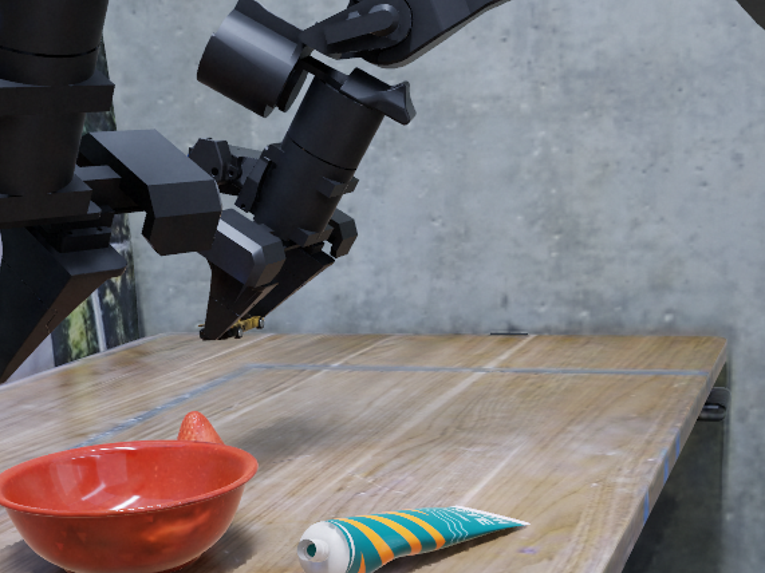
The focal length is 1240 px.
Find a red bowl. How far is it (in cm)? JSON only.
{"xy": [162, 500], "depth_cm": 82.2}
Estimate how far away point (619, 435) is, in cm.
98.6
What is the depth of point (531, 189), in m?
1.45
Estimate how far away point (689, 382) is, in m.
1.16
